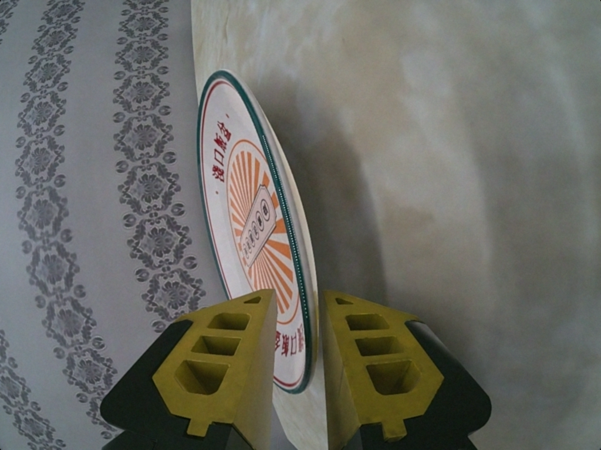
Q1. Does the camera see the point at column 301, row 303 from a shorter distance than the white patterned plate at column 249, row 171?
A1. Yes.

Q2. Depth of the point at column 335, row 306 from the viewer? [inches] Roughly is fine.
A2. Around 3 in.

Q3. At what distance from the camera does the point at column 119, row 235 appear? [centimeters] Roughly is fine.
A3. Around 22 cm.

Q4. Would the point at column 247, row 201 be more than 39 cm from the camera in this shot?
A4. No.

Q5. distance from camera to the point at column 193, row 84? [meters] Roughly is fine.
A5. Around 0.27 m.

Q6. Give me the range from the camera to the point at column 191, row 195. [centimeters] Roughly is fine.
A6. Around 27 cm.

